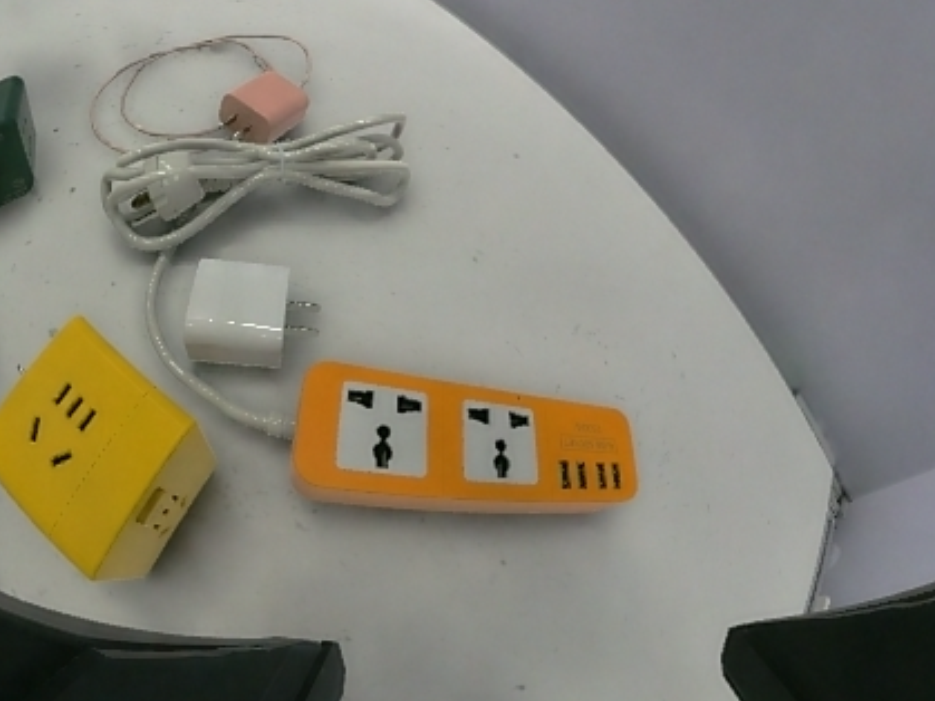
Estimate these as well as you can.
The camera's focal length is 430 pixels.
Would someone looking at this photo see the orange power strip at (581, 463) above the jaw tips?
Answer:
yes
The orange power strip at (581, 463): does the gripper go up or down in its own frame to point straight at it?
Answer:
down
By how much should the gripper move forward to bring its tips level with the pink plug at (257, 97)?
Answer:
16.7 cm
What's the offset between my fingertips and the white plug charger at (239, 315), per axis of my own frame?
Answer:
10.9 cm left / 5.9 cm up / 9.4 cm forward
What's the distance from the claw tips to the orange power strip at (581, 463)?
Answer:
13.0 cm
